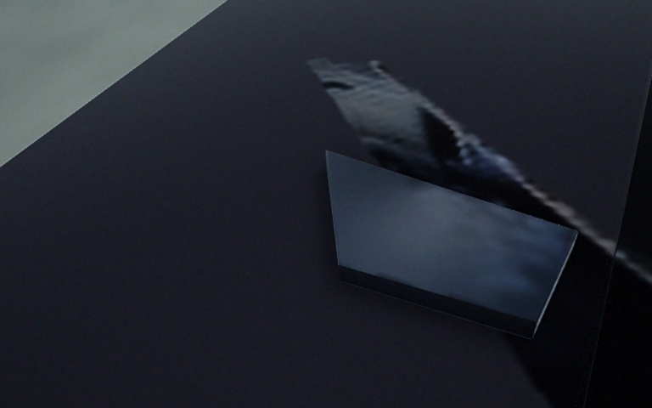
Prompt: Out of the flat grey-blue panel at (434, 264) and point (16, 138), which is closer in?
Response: the flat grey-blue panel at (434, 264)

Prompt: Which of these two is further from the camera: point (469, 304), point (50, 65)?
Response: point (50, 65)

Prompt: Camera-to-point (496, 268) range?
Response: ~120 millimeters

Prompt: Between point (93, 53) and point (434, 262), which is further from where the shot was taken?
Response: point (93, 53)

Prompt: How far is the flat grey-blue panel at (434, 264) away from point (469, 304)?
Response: ~13 millimeters

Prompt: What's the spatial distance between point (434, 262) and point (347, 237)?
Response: ~23 millimeters

